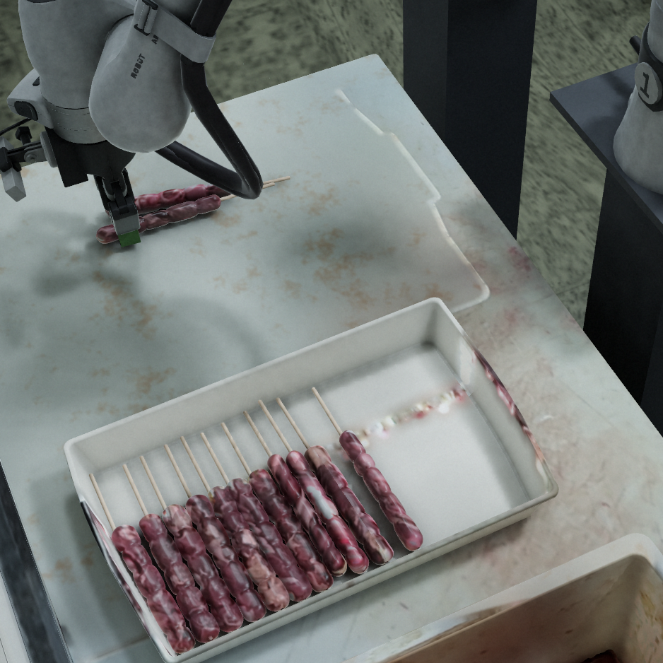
The meat skewer at 162,220 and the spot at 468,430: distance? Answer in feet. Answer: 1.5 feet.
Looking at this photo, what's the depth of the meat skewer at 162,220? Answer in feet. Answer: 5.2 feet.
distance from camera to the spot at 223,588? Answer in feet. Answer: 4.2 feet.
Estimate the distance from the camera to the spot at 406,516. Answer in feet. Answer: 4.3 feet.
depth check: the spot at 468,430 vs the spot at 630,536, which is farther Answer: The spot at 468,430.
How far off is the spot at 135,458 from the spot at 280,464? Answer in feet. Answer: 0.5 feet.
Tell me the distance from the camera to the spot at 135,458. Answer in feet. Answer: 4.5 feet.
